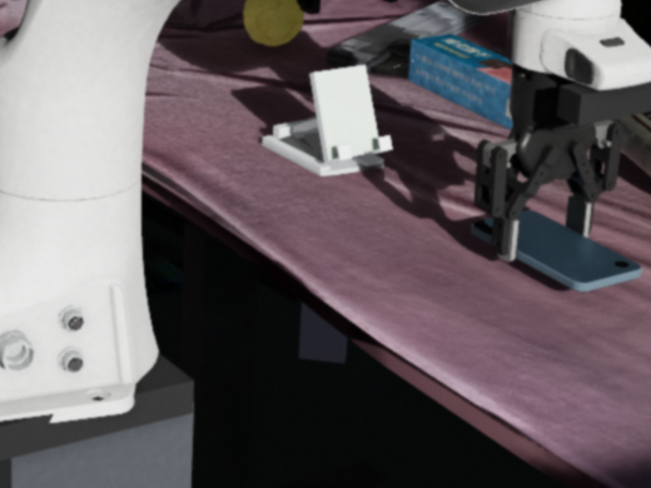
What depth does the camera see the white phone stand at 334,96 at? Roughly is fine. Spell it out.
One hundred seventy-seven centimetres.
What depth does the camera see the yellow ball at 274,14 at? Roughly is fine. Spell it out.
Two hundred eleven centimetres.
What depth does the camera see the smartphone at 541,233 at? Roughly is fine. Spell it out.
One hundred sixty-one centimetres.
What depth does the camera see the plastic bag at 398,65 at? Roughly is fine. Spell it out.
Two hundred four centimetres.
What depth does the camera see pixel 465,53 at? Roughly is fine. Spell it out.
Two hundred one centimetres.
What depth does the camera see pixel 397,235 at? Roughly is fine. Spell it out.
One hundred sixty-four centimetres.
What's the camera's distance to pixel 20,125? Roughly is fine. Spell it out.
One hundred twenty-two centimetres.
